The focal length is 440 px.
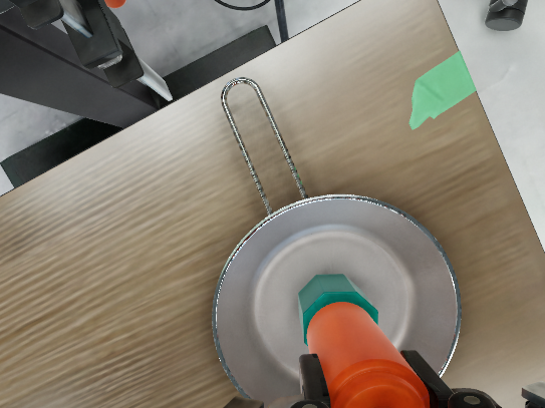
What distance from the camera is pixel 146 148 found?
0.834 ft

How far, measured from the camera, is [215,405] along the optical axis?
0.264 metres

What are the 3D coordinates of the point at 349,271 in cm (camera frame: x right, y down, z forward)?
(4.6, 4.0, 25.7)

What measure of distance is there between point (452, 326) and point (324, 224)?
0.091 metres

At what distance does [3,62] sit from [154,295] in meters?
0.318

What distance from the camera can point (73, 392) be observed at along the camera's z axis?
263mm

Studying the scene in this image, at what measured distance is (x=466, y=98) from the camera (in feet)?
0.831

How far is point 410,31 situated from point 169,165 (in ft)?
0.499

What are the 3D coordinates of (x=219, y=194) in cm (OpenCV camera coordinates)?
(-3.0, -0.4, 25.6)

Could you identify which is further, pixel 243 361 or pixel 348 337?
pixel 243 361

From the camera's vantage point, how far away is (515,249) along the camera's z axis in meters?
0.259

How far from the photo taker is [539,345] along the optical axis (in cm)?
26.2

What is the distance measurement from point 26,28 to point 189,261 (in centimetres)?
32.2

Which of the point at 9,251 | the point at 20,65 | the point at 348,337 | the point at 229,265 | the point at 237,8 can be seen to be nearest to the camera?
the point at 348,337

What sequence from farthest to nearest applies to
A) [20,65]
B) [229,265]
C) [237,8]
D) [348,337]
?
[237,8] → [20,65] → [229,265] → [348,337]

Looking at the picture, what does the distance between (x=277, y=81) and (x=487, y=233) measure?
150 millimetres

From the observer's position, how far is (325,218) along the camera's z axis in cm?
24.5

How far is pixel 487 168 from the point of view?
256mm

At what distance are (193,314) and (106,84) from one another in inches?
18.27

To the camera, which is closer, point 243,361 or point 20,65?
point 243,361

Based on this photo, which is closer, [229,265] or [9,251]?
[229,265]

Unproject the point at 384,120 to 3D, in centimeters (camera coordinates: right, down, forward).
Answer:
(6.4, -4.6, 25.4)

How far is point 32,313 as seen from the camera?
26.0 centimetres
